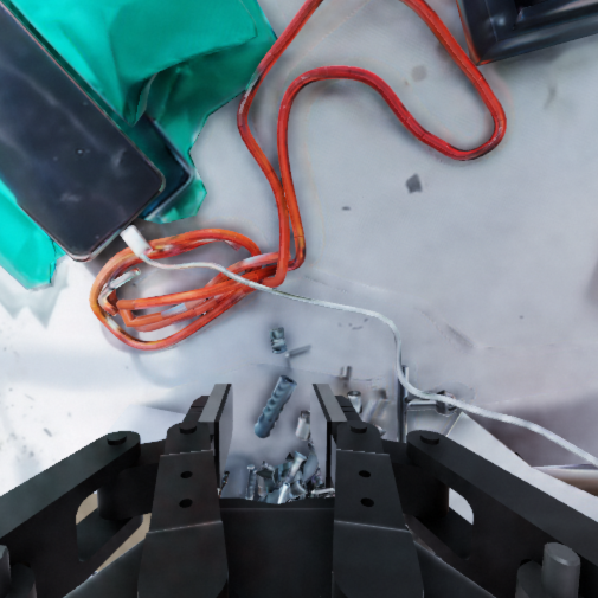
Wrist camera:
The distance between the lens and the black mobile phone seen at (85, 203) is 206mm.
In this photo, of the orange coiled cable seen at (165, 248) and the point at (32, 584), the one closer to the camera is the point at (32, 584).
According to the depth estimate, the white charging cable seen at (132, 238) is 211mm from the camera.
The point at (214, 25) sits 201mm from the camera.
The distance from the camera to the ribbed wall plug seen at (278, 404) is 237mm.
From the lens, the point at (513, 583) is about 79mm away.
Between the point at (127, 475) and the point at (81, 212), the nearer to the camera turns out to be the point at (127, 475).
